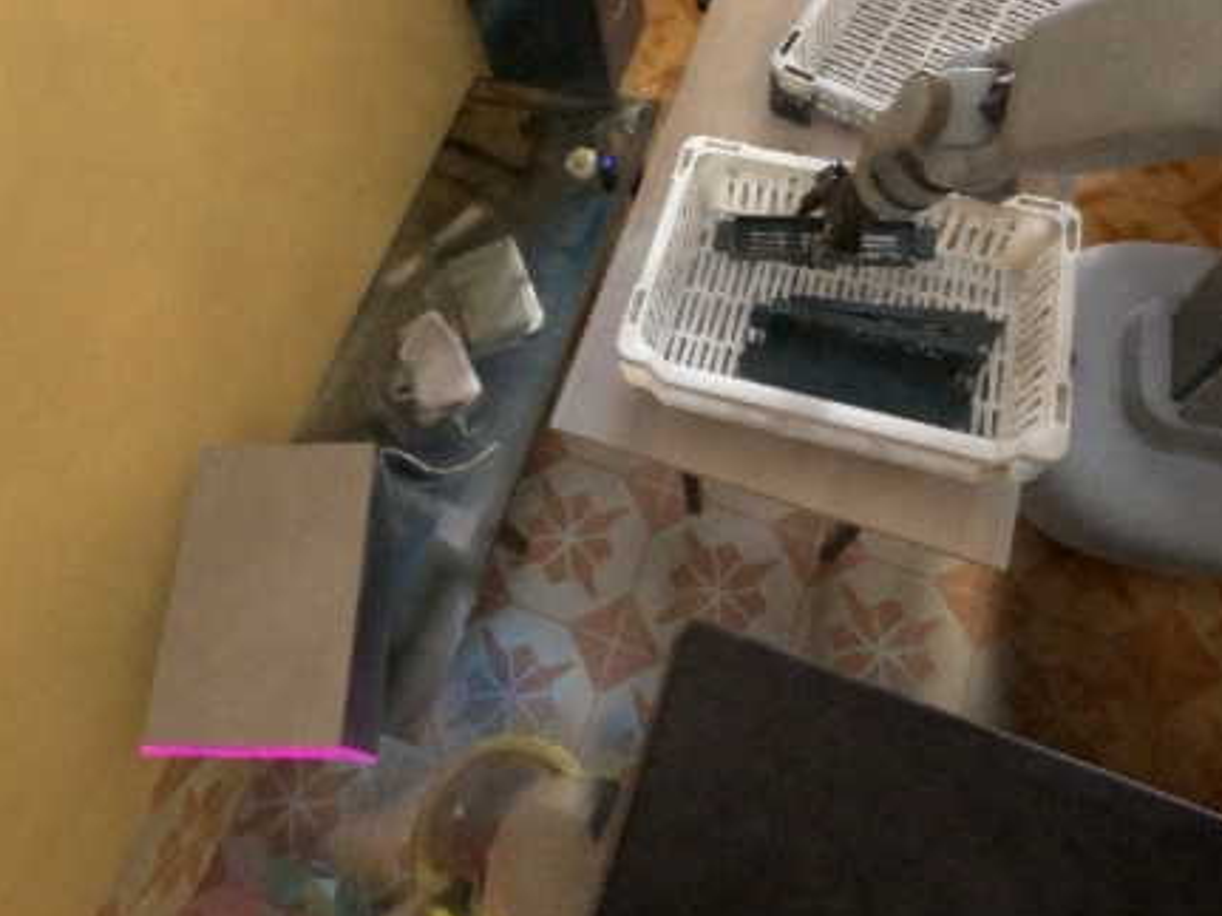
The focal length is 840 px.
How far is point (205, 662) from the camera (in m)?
1.002
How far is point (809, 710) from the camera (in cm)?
87.8
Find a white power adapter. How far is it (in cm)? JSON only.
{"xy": [421, 370], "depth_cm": 134.6}
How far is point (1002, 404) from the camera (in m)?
0.856
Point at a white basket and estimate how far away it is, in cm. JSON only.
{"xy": [1033, 228], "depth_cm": 88.6}
